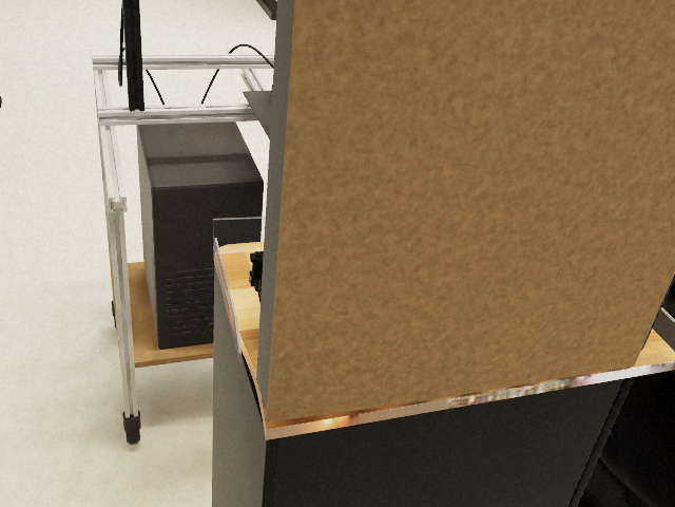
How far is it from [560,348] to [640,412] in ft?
1.368

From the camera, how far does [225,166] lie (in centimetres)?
106.5

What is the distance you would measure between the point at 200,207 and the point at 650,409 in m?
0.665

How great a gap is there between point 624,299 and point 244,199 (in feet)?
1.952

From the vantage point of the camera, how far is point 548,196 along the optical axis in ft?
1.675

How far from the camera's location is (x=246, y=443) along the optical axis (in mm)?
656

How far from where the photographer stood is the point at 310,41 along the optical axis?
39.7cm

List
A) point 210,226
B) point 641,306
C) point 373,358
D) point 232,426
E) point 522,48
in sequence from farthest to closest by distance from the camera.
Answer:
point 210,226 → point 232,426 → point 641,306 → point 373,358 → point 522,48

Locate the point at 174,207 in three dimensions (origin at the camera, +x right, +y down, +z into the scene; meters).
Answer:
(-0.231, -0.065, 1.021)

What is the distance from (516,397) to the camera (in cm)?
63.3

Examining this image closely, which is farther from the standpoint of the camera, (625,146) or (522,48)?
(625,146)

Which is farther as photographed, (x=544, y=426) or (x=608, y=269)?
(x=544, y=426)

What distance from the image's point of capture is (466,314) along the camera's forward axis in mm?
553

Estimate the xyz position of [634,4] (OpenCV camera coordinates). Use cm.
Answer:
(18.2, -15.3, 44.3)

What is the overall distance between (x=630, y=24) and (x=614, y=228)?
161mm

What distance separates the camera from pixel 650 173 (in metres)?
0.529

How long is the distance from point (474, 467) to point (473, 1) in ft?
1.430

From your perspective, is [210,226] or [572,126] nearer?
[572,126]

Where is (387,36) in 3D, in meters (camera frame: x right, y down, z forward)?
(0.028, -0.122, 0.407)

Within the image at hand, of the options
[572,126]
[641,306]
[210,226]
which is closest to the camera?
[572,126]

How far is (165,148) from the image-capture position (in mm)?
1093

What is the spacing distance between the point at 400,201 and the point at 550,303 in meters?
0.180

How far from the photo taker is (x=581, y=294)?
58.1cm
